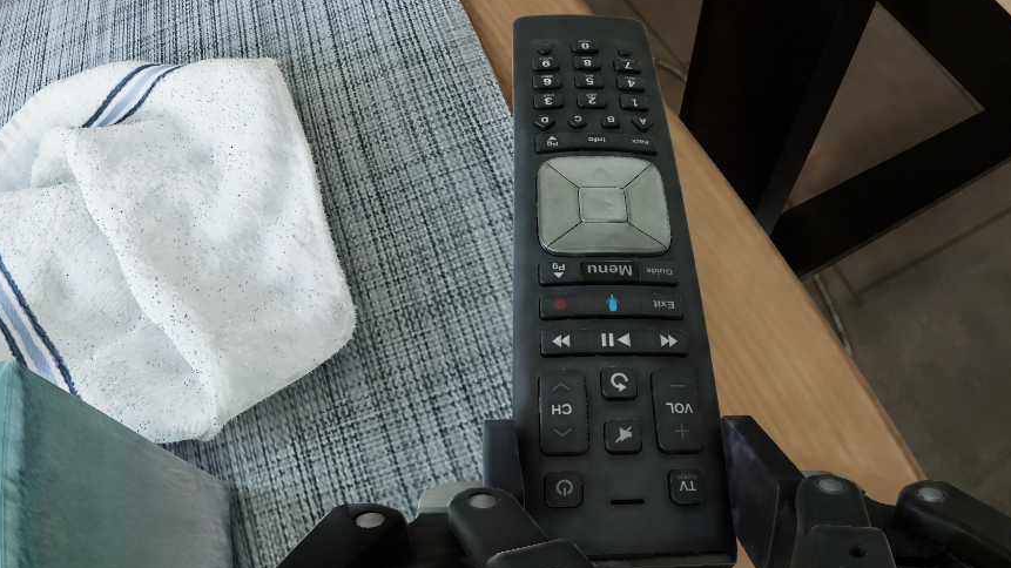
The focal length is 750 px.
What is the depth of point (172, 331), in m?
0.235
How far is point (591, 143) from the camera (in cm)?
20.6
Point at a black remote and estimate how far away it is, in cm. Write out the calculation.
Location: (610, 242)
Edge pixels: (513, 312), (699, 288)
Span in the image = √((699 − 513)² + (312 − 288)²) = 188 px
Physical span ≈ 4.7 cm
Depth = focal length × physical span / span in the image = 750 × 4.7 / 188 = 18.8 cm
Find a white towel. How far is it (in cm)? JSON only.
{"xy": [177, 198], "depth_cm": 27.0}
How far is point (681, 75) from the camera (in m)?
1.100
